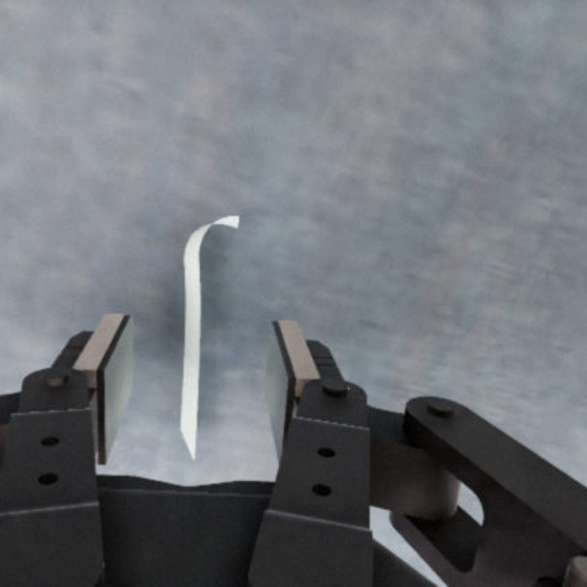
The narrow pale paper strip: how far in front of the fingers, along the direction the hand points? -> 1.9 centimeters
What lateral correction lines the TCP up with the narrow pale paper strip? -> Left 0.4 centimeters
